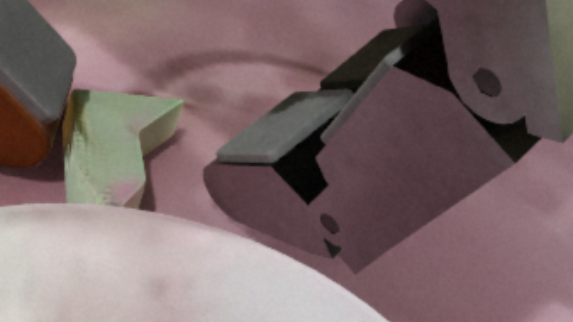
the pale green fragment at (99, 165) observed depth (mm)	223
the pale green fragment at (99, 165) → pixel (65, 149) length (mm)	19
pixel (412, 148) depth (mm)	174
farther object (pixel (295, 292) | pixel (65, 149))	pixel (65, 149)
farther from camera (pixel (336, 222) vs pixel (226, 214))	pixel (226, 214)
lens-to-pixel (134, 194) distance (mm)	219
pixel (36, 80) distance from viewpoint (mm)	217
